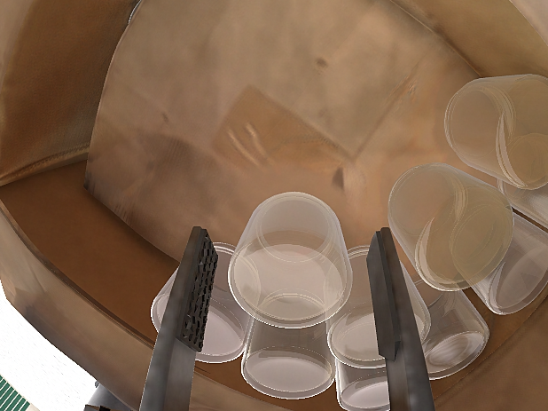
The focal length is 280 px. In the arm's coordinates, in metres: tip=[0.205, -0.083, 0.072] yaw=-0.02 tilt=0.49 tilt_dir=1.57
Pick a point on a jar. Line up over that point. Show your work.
Jar: at (513, 109)
Going straight down, the gripper lands at: (295, 201)
Error right in the picture ≈ 0.101 m
Error up in the picture ≈ 0.065 m
Picture right, in the arm's axes = (cos(yaw), sin(yaw)) = (cos(-0.02), sin(-0.02)) = (1.000, -0.020)
Picture up, in the arm's axes = (-sin(yaw), cos(yaw)) = (0.020, 1.000)
Move = error right × picture right + error up × picture up = 0.101 × (1.000, -0.020) + 0.065 × (0.020, 1.000) = (0.102, 0.063) m
New position = tip + move = (0.205, -0.083) + (0.102, 0.063) = (0.307, -0.020) m
Length of the move = √(0.102² + 0.063²) = 0.120 m
Lined up already (within 0.02 m)? 0.120 ≥ 0.02, so no
